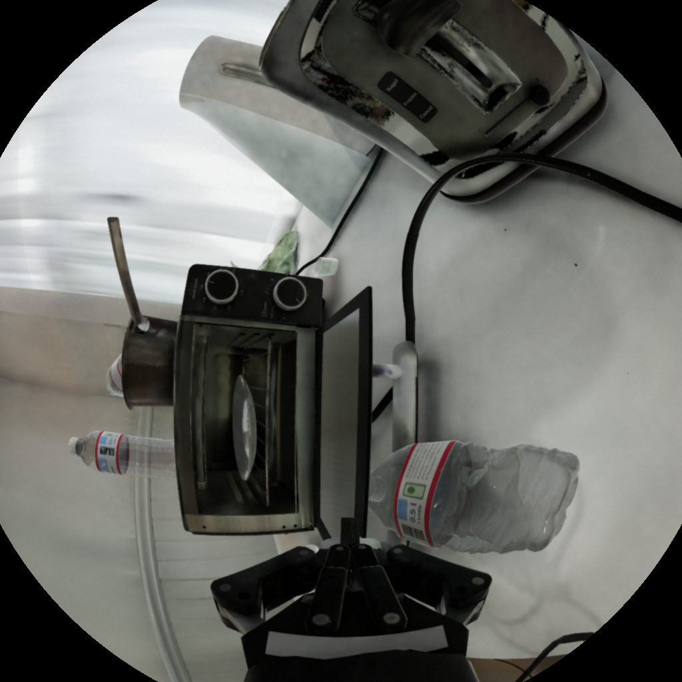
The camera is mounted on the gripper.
Input: gripper to the saucepan at (156, 383): go left or go right?
Output: Left
Input: Given the gripper's current pointing direction, how far ahead of the fingertips is the white paper towel roll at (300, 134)? No need to be exact. Spell it out.
Output: Six centimetres
Input: Give the depth of the plate at (244, 455) relative to the camera. No need to be exact. Spell it out.
Output: Forty-one centimetres
